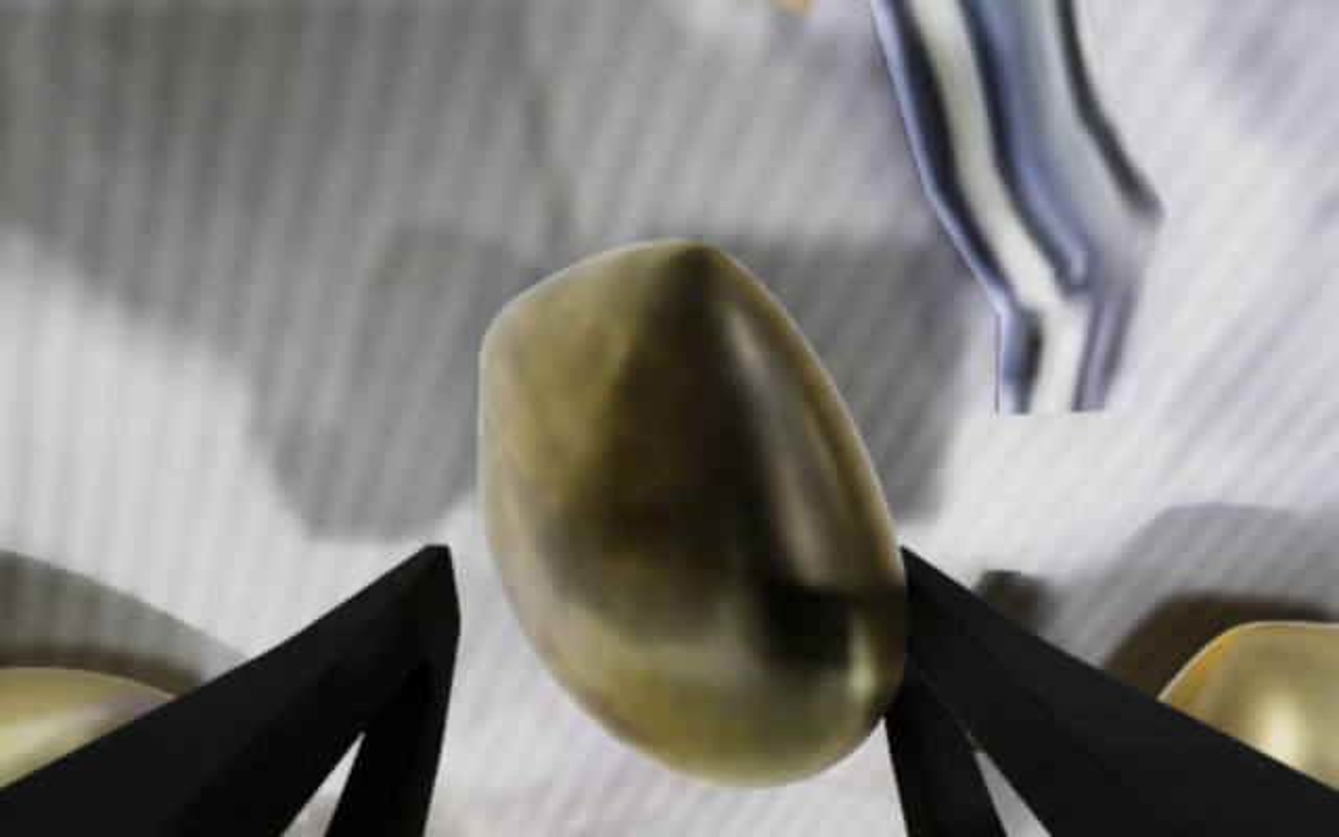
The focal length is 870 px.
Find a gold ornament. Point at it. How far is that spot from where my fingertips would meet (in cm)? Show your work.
Where the fingertips would meet: pixel (664, 582), depth ≈ 11.7 cm
Gold ornament: pixel (639, 390), depth ≈ 9.0 cm
Ahead = object depth − fingertip depth = 9.0 − 11.7 = -2.7 cm
Right of the fingertips ≈ -0.3 cm
Down from the fingertips ≈ -2.5 cm
Straight-line distance = √(ahead² + right² + down²) = √((-2.7)² + (-0.3)² + (-2.5)²) = 3.7 cm
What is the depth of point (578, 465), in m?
0.10
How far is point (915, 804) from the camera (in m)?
0.10
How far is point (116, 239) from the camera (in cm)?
12.0
